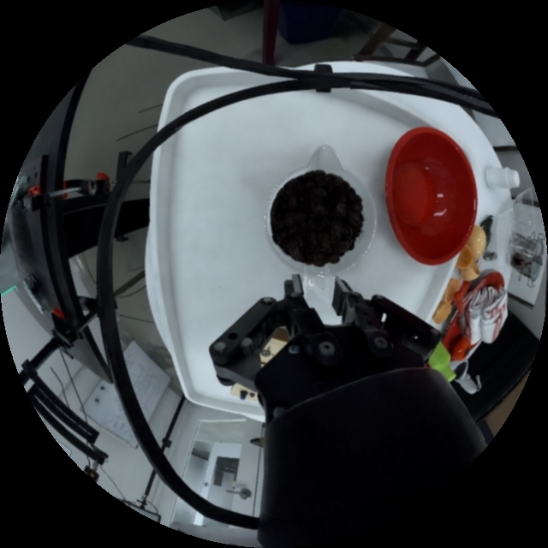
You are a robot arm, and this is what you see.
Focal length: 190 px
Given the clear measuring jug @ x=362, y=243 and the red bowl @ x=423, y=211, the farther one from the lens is the red bowl.
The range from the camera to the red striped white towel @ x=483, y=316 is 20.9 cm.
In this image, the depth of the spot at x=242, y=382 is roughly 7.7 cm.
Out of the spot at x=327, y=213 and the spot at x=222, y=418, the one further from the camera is the spot at x=222, y=418.
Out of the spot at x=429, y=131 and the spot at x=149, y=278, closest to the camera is the spot at x=429, y=131.
